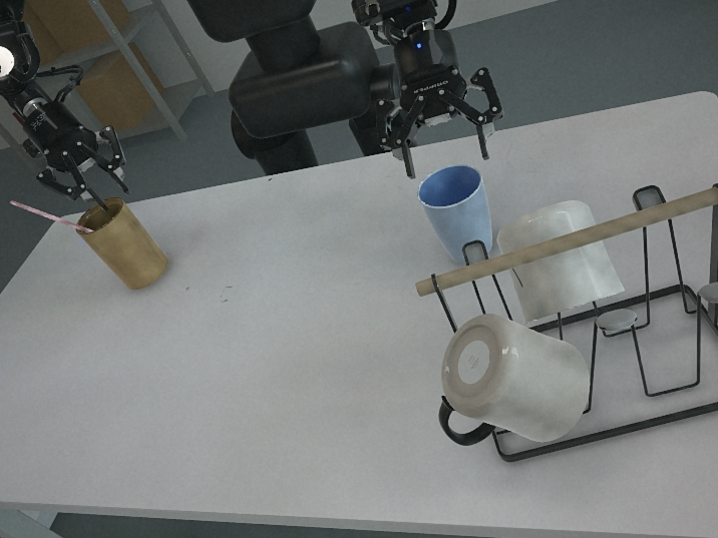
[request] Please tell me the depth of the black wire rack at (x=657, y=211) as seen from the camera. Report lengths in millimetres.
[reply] 496 millimeters
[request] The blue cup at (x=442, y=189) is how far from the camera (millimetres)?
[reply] 788 millimeters
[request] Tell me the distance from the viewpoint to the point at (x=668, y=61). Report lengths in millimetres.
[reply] 2137 millimeters
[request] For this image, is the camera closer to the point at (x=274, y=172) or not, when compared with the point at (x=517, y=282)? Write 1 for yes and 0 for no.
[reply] 0
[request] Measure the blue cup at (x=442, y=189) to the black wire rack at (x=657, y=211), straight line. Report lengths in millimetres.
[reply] 323 millimeters
